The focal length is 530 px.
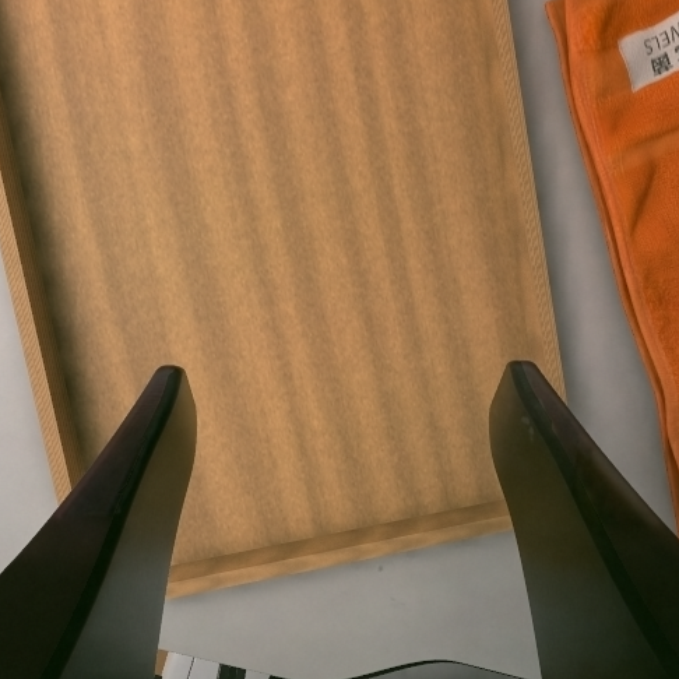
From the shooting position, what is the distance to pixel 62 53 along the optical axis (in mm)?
251

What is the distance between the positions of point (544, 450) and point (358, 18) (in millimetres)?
245

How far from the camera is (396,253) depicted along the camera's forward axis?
276 millimetres

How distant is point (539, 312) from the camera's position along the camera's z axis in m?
0.269

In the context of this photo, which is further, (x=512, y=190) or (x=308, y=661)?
(x=308, y=661)

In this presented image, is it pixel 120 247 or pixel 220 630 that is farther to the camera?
pixel 220 630

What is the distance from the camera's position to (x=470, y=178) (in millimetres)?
274

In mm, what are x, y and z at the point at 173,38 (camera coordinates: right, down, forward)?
(-83, -151, 254)

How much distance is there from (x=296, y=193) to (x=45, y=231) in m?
0.129

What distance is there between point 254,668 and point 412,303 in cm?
22.3

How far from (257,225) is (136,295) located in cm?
7.2

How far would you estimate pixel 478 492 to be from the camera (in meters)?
0.297

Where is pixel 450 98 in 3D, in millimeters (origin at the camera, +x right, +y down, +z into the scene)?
(58, -125, 267)

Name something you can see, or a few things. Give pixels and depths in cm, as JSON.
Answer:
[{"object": "wooden tray wall", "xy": [542, 316], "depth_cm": 26.9}]

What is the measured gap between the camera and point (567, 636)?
0.091 meters

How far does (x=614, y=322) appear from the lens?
298 millimetres

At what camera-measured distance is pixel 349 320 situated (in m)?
0.279
